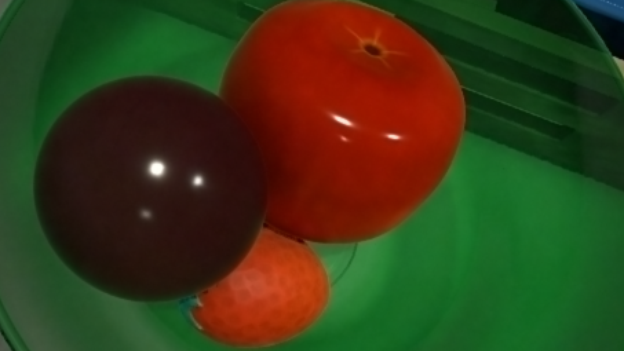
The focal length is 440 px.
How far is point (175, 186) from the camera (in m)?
0.086
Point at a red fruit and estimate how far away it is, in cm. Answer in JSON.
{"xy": [390, 121], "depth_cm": 10.6}
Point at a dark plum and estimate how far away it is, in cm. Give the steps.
Position in the image: (170, 231)
Endpoints: (33, 188), (268, 188)
Size in the image = 268 − 33 = 235 px
Real size ≈ 5.0 cm
Depth = focal length × real size / size in the image = 440 × 5.0 / 235 = 9.4 cm
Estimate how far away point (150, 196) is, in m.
0.085
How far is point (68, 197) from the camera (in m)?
0.087
